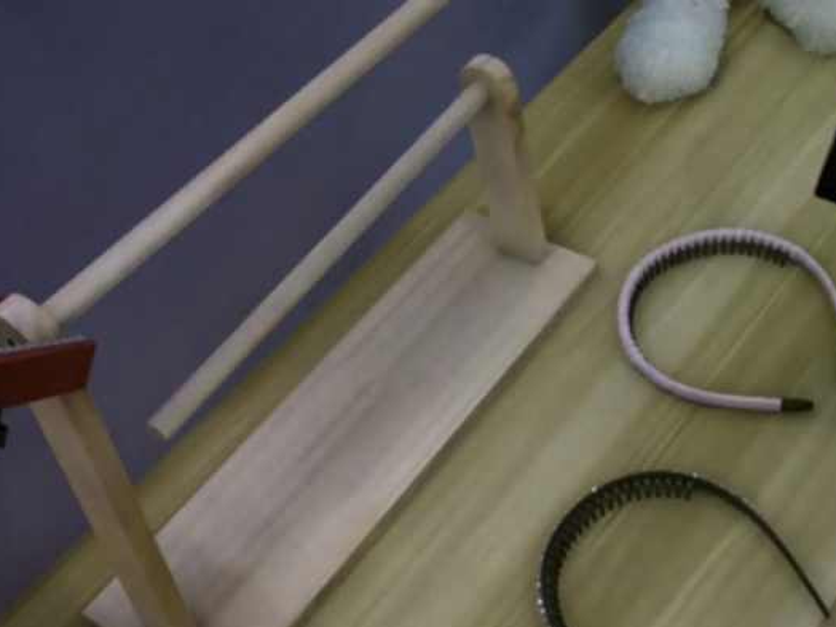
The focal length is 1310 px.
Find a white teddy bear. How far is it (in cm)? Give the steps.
Location: (685, 55)
Opposite edges: (614, 51), (721, 51)
Apparent size = 721 − 614 = 107 px
Real size ≈ 7.3 cm
Distance from the camera = focal length × real size / apparent size = 1310 × 7.3 / 107 = 89.4 cm
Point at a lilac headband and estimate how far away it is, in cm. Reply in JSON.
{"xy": [717, 235], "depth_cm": 78.7}
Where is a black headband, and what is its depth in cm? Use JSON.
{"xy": [672, 477], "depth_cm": 68.3}
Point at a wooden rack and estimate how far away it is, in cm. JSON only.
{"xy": [205, 579], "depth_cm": 68.1}
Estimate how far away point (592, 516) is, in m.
0.68
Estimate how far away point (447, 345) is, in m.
0.77
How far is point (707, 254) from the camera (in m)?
0.79
